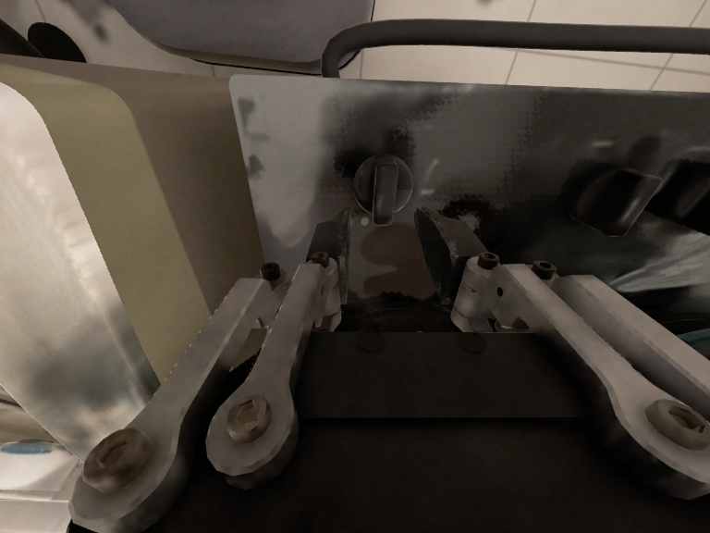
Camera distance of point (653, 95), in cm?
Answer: Point (653, 95) sits about 13.5 cm away.
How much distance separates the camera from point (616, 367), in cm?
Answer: About 3.7 cm from the camera.
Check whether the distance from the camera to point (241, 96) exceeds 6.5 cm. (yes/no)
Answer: Yes.
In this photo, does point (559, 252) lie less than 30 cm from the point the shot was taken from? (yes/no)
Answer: Yes.
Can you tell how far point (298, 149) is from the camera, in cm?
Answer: Close to 15.5 cm.
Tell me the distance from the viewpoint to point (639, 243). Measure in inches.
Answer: 7.3 in.
